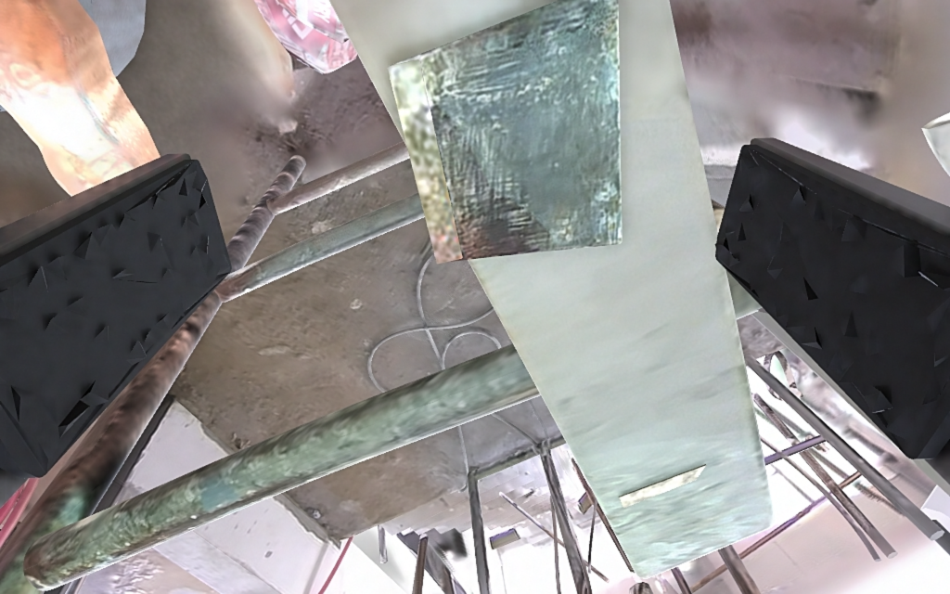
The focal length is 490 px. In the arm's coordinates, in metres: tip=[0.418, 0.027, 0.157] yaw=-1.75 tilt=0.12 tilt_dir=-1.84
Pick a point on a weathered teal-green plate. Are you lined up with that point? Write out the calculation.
Weathered teal-green plate: pixel (542, 134)
Going straight down, the gripper lands at: (437, 104)
Gap right in the picture ≈ 0.042 m
Gap up in the picture ≈ -0.013 m
Picture right, in the arm's axes = (cos(yaw), sin(yaw)) = (cos(-1.75), sin(-1.75)) = (-0.178, -0.984)
Picture up, in the arm's axes = (-sin(yaw), cos(yaw)) = (0.984, -0.178)
Move = gap right × picture right + gap up × picture up = 0.042 × (-0.178, -0.984) + (-0.013) × (0.984, -0.178) = (-0.020, -0.039) m
Goal = tip + move = (0.418, 0.027) + (-0.020, -0.039) = (0.398, -0.012) m
Distance to move = √((-0.020)² + (-0.039)²) = 0.044 m
Lined up (within 0.02 m)? 0.044 ≥ 0.02, so no
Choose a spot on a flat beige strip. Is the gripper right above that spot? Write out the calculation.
Flat beige strip: pixel (668, 484)
Going straight down, the gripper lands at: (437, 104)
Gap right in the picture ≈ 0.136 m
Gap up in the picture ≈ -0.243 m
Picture right, in the arm's axes = (cos(yaw), sin(yaw)) = (cos(-1.75), sin(-1.75)) = (-0.178, -0.984)
Picture up, in the arm's axes = (-sin(yaw), cos(yaw)) = (0.984, -0.178)
Move = gap right × picture right + gap up × picture up = 0.136 × (-0.178, -0.984) + (-0.243) × (0.984, -0.178) = (-0.263, -0.091) m
Goal = tip + move = (0.418, 0.027) + (-0.263, -0.091) = (0.155, -0.064) m
Distance to move = √((-0.263)² + (-0.091)²) = 0.278 m
Lined up (within 0.02 m)? 0.278 ≥ 0.02, so no
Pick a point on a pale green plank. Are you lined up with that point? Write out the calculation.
Pale green plank: pixel (611, 383)
Going straight down, the gripper lands at: (437, 104)
Gap right in the picture ≈ 0.088 m
Gap up in the picture ≈ -0.152 m
Picture right, in the arm's axes = (cos(yaw), sin(yaw)) = (cos(-1.75), sin(-1.75)) = (-0.178, -0.984)
Picture up, in the arm's axes = (-sin(yaw), cos(yaw)) = (0.984, -0.178)
Move = gap right × picture right + gap up × picture up = 0.088 × (-0.178, -0.984) + (-0.152) × (0.984, -0.178) = (-0.165, -0.060) m
Goal = tip + move = (0.418, 0.027) + (-0.165, -0.060) = (0.253, -0.033) m
Distance to move = √((-0.165)² + (-0.060)²) = 0.176 m
Lined up (within 0.02 m)? 0.176 ≥ 0.02, so no
